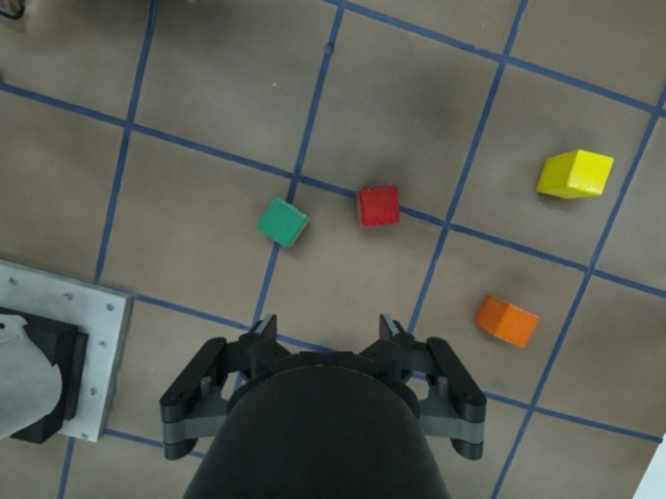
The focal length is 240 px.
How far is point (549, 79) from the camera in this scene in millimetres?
345

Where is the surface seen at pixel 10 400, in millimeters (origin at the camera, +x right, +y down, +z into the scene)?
(-389, 183, 293)

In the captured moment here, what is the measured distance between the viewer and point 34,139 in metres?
0.34

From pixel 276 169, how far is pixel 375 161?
0.476ft

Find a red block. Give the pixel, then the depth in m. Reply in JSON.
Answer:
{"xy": [375, 206], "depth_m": 0.313}

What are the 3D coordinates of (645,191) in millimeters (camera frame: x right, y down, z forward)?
(471, -87, 365)

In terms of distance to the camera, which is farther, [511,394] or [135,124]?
[511,394]

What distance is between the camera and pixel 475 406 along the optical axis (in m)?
0.10

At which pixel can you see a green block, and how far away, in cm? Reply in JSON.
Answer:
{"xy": [283, 229], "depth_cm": 31.5}

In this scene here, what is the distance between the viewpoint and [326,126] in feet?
1.14

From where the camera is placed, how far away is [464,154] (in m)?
0.35

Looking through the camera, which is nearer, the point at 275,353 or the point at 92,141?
the point at 275,353

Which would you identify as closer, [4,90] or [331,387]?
[331,387]

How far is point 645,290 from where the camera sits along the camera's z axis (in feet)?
1.26

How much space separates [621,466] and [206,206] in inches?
32.23

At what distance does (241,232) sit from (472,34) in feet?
1.41

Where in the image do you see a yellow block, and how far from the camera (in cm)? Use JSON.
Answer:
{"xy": [559, 177], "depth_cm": 32.7}

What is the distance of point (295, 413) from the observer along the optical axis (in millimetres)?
61

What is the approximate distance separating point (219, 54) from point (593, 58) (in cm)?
52.6

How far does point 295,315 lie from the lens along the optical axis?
381mm

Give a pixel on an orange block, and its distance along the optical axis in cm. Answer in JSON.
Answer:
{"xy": [515, 332], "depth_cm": 33.5}
